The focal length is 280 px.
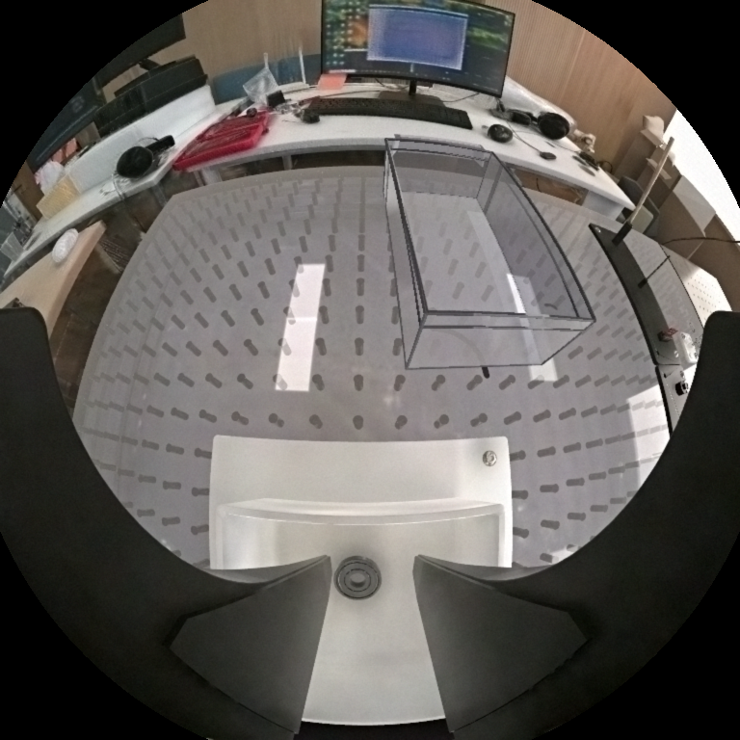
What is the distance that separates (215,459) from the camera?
139mm

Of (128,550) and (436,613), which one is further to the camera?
(436,613)

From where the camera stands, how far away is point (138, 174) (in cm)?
39.3

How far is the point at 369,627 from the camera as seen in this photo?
0.345 ft

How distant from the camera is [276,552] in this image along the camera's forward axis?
0.119 metres

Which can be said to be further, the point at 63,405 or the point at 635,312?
the point at 635,312

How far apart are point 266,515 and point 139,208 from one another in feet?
3.492

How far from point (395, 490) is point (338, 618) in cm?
8.2

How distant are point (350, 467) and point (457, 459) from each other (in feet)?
0.192

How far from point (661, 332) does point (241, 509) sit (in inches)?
14.85

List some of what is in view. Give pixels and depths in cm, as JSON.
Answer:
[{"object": "clear container", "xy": [501, 266], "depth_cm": 20.1}, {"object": "keyboard", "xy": [441, 117], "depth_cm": 47.6}, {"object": "metal ring", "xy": [345, 572], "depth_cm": 11.2}, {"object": "red case", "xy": [201, 147], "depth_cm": 40.9}]

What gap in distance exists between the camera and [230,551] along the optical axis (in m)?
0.083

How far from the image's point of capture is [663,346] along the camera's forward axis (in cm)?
17.7

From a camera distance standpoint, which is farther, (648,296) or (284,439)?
(648,296)

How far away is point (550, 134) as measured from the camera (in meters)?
0.538

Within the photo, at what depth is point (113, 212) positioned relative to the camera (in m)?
0.556

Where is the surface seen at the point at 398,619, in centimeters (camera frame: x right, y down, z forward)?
(1.5, 13.5, 10.7)

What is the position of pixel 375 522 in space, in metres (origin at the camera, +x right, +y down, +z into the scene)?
(0.002, 0.052, 0.085)
